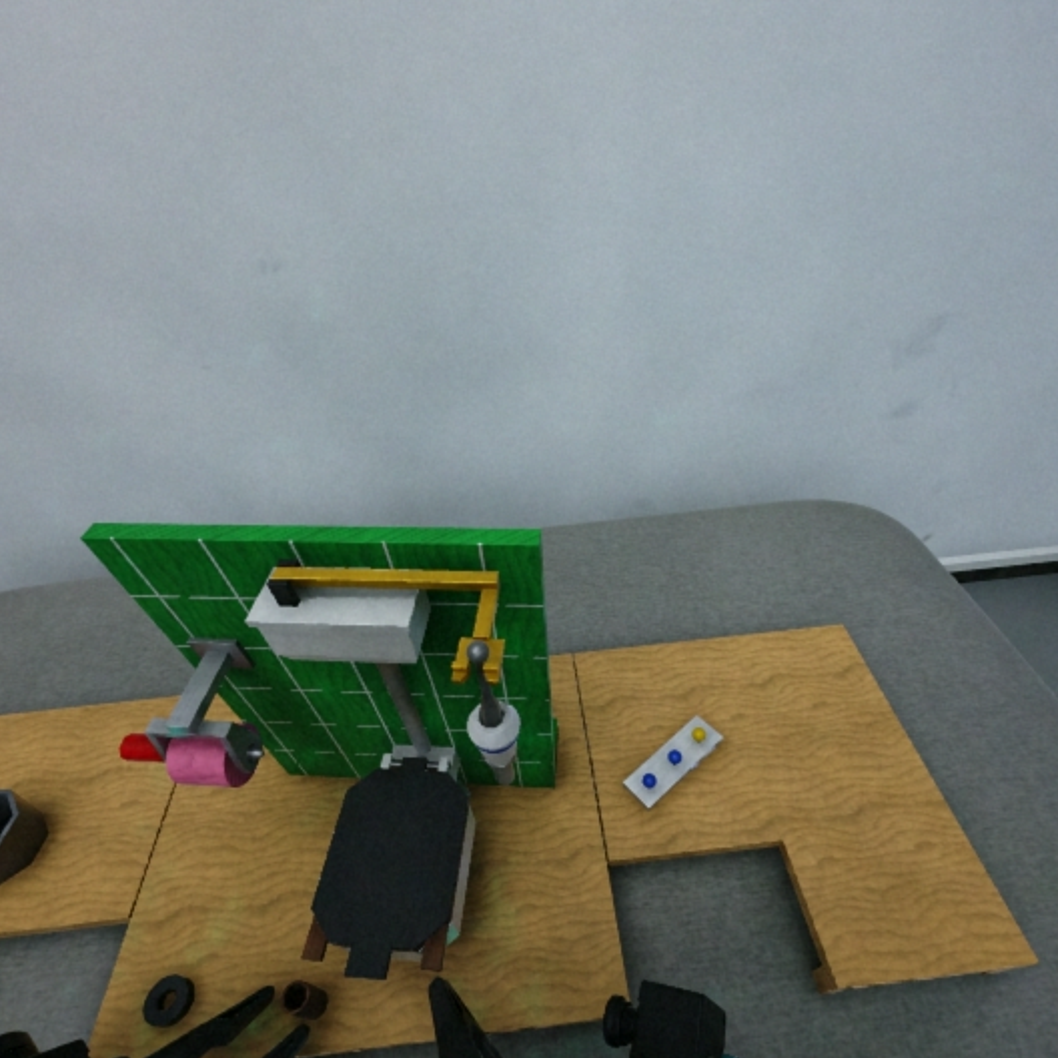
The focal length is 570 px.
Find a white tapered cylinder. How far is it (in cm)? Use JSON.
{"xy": [497, 738], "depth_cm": 22.6}
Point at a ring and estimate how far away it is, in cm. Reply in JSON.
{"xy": [157, 1008], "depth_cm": 31.7}
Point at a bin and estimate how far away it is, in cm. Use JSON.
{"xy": [5, 838], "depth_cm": 35.9}
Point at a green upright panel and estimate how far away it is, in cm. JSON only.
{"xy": [351, 698], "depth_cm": 32.3}
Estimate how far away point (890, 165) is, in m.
0.525
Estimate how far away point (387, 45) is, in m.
0.434
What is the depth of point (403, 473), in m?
0.724
